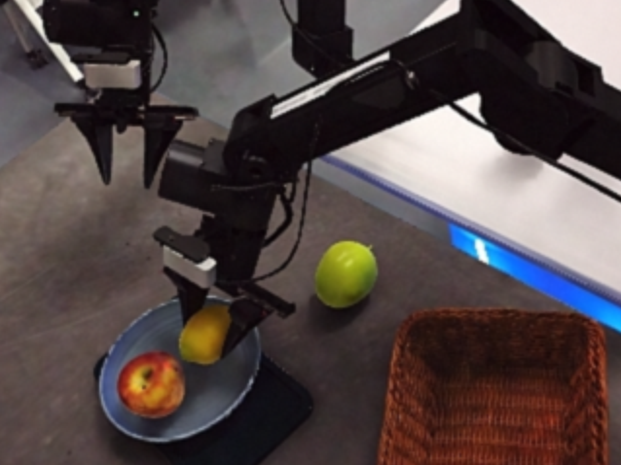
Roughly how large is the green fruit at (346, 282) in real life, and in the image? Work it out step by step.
Actual size ~ 7.5 cm
Edge pixels: (346, 241), (346, 306)
Apparent size = 306 - 241 = 65 px
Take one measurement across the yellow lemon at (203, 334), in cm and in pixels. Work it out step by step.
Actual size ~ 6.5 cm
Edge pixels: (196, 361), (212, 305)
Apparent size = sqrt((212 - 196)**2 + (361 - 305)**2) = 58 px
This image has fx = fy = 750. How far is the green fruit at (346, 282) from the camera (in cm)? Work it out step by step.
Distance from the camera = focal length * actual size / apparent size = 750 * 7.5 / 65 = 86.5 cm
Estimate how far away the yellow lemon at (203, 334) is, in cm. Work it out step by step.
Distance from the camera = focal length * actual size / apparent size = 750 * 6.5 / 58 = 84.1 cm
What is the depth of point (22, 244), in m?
1.15
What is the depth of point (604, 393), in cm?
67.6
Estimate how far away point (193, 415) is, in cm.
85.0
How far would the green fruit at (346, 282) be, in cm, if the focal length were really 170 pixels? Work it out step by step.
Distance from the camera = focal length * actual size / apparent size = 170 * 7.5 / 65 = 19.6 cm
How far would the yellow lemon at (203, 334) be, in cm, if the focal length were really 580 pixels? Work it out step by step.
Distance from the camera = focal length * actual size / apparent size = 580 * 6.5 / 58 = 65.0 cm
